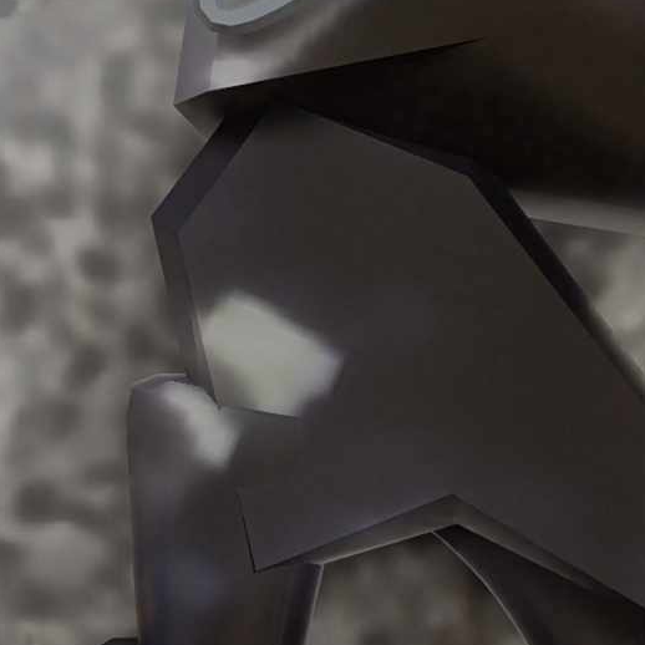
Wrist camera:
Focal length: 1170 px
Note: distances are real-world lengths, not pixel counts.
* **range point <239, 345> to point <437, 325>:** 16 mm
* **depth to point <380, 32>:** 87 mm
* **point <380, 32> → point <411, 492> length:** 37 mm
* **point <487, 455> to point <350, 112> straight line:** 30 mm
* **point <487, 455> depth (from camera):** 97 mm
